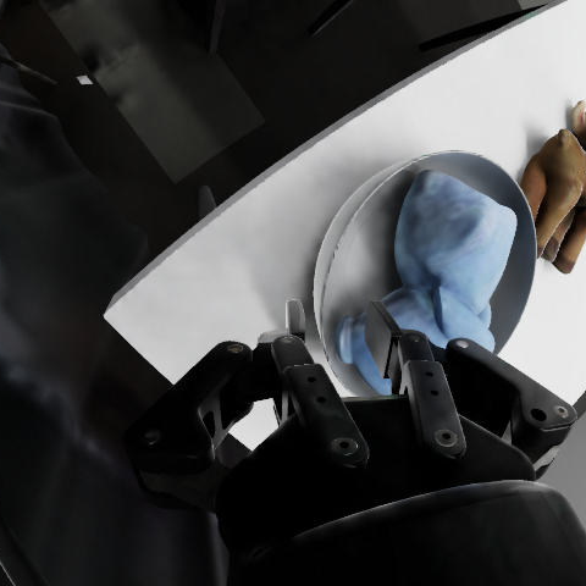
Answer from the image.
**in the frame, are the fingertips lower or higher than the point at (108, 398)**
higher

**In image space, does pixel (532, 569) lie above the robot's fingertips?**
no

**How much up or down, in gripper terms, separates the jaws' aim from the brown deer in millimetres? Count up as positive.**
90

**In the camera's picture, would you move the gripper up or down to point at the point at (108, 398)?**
down

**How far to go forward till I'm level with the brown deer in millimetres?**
81

